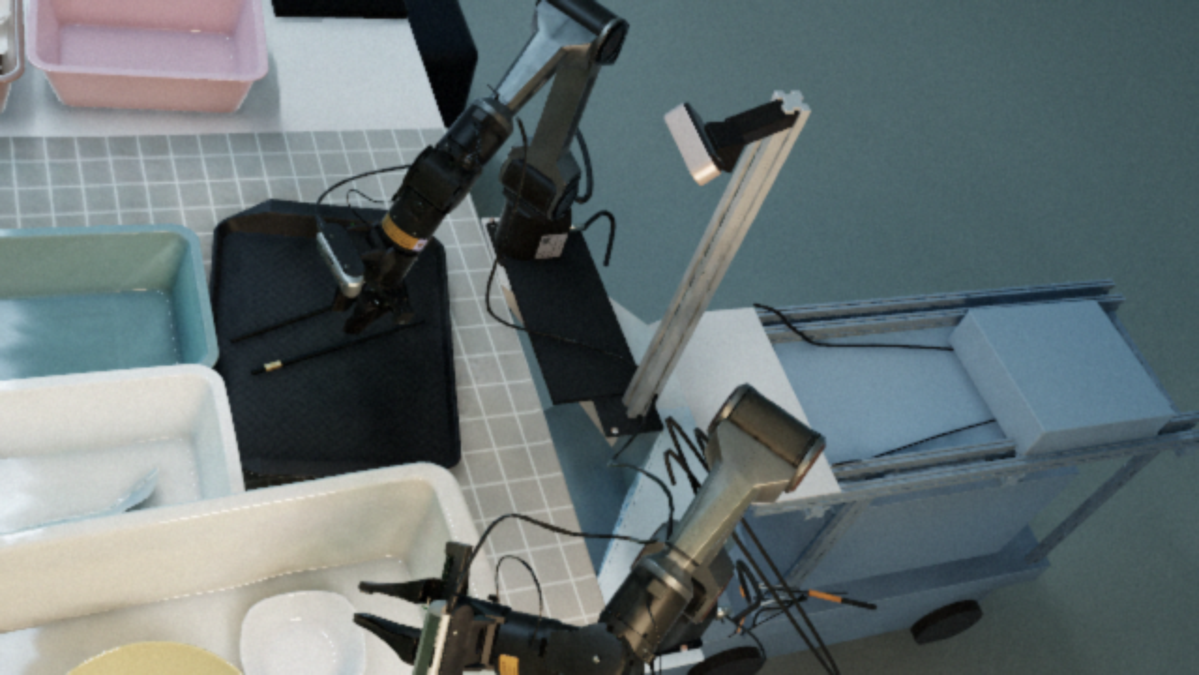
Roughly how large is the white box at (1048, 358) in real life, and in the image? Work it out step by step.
Actual size ≈ 24.4 cm
Opposite edges: (1016, 305), (1102, 444)
Size in pixels = sqrt((1102 - 1016)^2 + (444 - 305)^2) = 163 px
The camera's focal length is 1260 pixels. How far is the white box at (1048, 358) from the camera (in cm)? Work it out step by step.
Distance from the camera = focal length * actual size / size in pixels = 1260 * 24.4 / 163 = 188.6 cm
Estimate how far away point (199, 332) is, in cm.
145.8
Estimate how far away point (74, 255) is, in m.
1.495
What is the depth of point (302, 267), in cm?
165.3
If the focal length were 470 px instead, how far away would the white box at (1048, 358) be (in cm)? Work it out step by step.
Distance from the camera = focal length * actual size / size in pixels = 470 * 24.4 / 163 = 70.4 cm
